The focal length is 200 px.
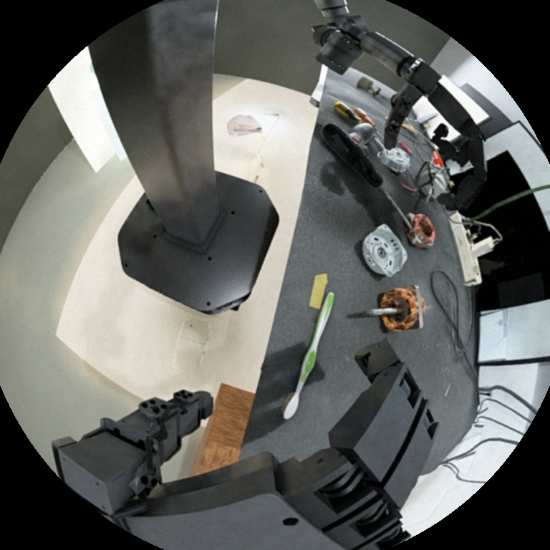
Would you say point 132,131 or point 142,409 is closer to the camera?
point 142,409

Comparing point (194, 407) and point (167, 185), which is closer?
point (194, 407)

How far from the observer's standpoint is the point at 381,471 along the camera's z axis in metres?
0.043

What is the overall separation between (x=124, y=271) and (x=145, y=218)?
0.205 metres

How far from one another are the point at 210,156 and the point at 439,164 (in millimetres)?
760

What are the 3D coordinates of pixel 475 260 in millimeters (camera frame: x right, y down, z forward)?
(566, -41, 376)

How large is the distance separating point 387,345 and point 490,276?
0.591 metres

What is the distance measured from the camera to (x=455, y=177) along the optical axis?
1.610 feet

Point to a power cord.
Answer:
(445, 311)

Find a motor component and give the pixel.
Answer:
(432,183)

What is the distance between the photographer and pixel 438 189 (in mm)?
383

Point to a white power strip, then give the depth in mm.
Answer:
(460, 231), 403 mm

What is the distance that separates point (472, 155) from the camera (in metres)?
0.135

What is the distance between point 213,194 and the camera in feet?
1.733

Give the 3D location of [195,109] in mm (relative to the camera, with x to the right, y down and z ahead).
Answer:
(-130, -268, 237)

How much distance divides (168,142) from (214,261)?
16.78 inches

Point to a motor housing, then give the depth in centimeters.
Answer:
(378, 248), 33.0 centimeters

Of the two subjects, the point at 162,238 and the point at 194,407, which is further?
the point at 162,238

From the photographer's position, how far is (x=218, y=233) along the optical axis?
65.7 centimetres

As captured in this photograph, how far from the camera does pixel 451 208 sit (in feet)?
0.712

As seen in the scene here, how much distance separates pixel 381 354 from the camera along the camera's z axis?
11.3cm
